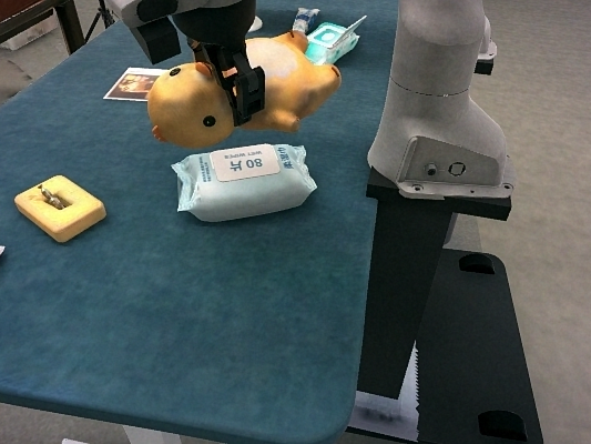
(1) Is the surface at (384, 138) out past 1700 mm from the camera? Write 1 for yes and 0 for no.
Solution: 0
(2) In this picture, how far from the camera is the yellow box near (59, 222) in millimetres?
Solution: Approximately 640 mm
(3) What's the range from the camera to the surface at (232, 1) in millimetres?
Solution: Approximately 380 mm
(4) Tell me how far into the scene the light blue pack near (222, 195) sits, measured from the camera. I need it in millimetres.
Solution: Approximately 660 mm
(5) Estimate the true distance between the yellow plush toy near (181, 104) and the yellow box near (59, 222). I need it in millimetres.
Solution: Approximately 268 mm
(6) At what distance from the camera does the yellow plush toy near (181, 104) appear in millimetres?
Solution: Approximately 493 mm
(7) Which sits in front relative to the camera, the surface at (394, 369) or the surface at (213, 159)?
Solution: The surface at (213, 159)
(8) For this image, is the camera closer to the surface at (389, 275) or not, when compared with the surface at (69, 211)? Write 1 for yes and 0 for no.
Solution: 0
